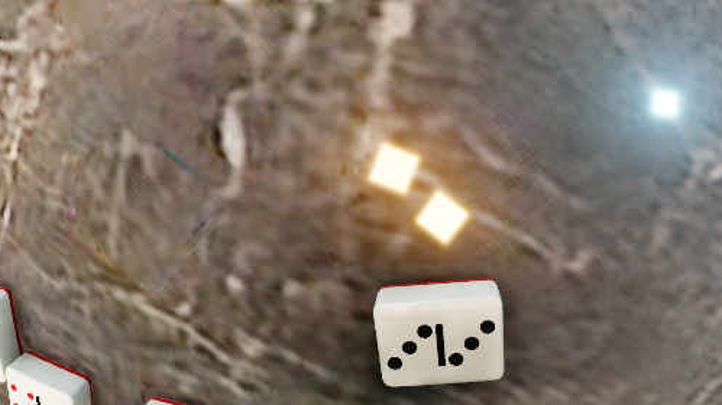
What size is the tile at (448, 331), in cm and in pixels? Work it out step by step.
Real size ≈ 2.9 cm
Endpoints: (376, 337), (503, 328)
Apparent size = √((503 - 376)² + (337 - 328)²) = 127 px
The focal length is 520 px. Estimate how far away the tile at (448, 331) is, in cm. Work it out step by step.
Depth = focal length · real size / apparent size = 520 · 2.9 / 127 = 11.9 cm
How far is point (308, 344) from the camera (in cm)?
13.3
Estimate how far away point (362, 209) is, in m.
0.12
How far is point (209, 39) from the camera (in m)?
0.11
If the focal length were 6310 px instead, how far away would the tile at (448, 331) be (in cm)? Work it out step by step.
Depth = focal length · real size / apparent size = 6310 · 2.9 / 127 = 144.1 cm
